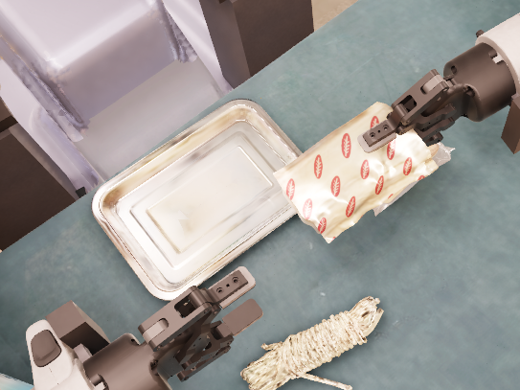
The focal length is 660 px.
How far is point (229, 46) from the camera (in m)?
1.152
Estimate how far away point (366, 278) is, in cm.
81.6
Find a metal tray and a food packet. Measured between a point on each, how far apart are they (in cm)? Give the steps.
Metal tray: at (163, 206), depth: about 85.0 cm
Food packet: at (326, 183), depth: about 67.6 cm
Difference across the image: about 22.0 cm
Depth difference = 85.0 - 67.6 = 17.4 cm
Straight-line distance = sqrt(difference across the image^2 + depth difference^2) = sqrt(22.0^2 + 17.4^2) = 28.0 cm
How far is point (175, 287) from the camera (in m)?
0.799
